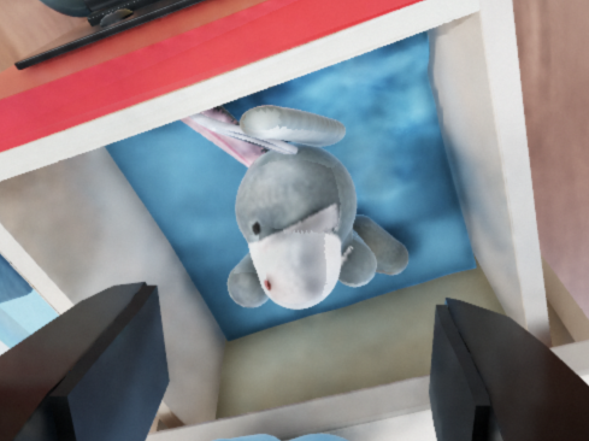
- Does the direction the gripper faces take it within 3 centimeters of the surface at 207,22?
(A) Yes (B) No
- (B)
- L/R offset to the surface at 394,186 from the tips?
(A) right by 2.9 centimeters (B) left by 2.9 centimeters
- (A)
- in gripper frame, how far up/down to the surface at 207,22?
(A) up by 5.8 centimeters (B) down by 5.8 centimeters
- (A)
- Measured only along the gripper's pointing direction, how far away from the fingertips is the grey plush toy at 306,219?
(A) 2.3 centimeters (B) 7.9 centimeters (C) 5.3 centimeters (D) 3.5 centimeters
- (A)
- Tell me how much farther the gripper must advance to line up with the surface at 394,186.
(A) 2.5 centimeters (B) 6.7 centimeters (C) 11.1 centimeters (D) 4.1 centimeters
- (B)
